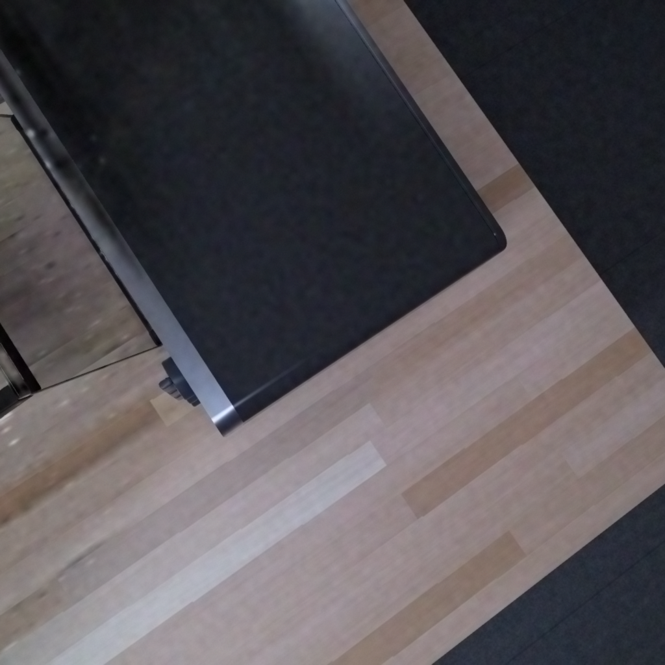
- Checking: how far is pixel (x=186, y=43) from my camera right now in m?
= 0.48
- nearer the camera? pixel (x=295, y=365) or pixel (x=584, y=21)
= pixel (x=295, y=365)
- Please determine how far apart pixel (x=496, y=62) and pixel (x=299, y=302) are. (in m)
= 1.38
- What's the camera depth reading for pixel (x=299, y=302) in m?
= 0.47
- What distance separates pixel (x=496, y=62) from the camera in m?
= 1.60
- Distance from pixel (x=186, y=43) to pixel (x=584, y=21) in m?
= 1.50
